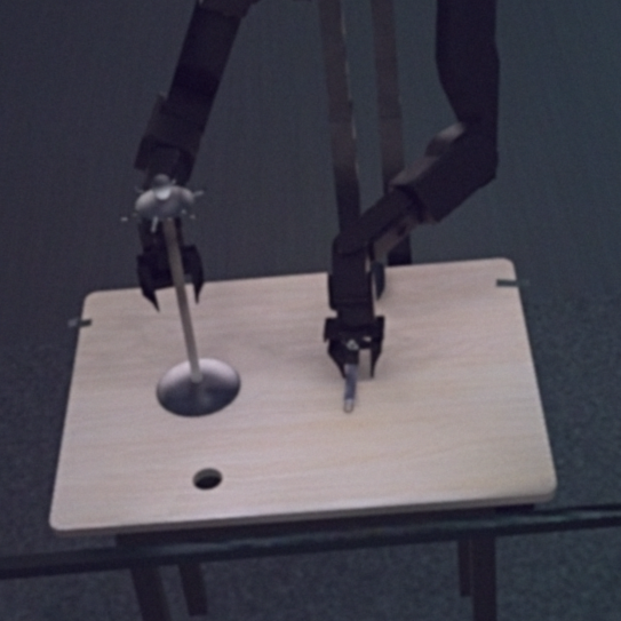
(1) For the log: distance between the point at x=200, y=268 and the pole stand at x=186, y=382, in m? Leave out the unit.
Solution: 0.20
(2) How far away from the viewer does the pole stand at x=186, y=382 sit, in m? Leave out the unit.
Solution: 2.52
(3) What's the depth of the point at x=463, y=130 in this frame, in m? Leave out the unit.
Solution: 2.47
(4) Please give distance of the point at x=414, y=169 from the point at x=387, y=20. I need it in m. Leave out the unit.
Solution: 0.35
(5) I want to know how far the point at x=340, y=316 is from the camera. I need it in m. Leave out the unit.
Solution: 2.44
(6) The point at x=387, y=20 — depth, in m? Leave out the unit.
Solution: 2.67
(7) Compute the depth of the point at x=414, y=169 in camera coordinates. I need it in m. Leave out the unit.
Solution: 2.48
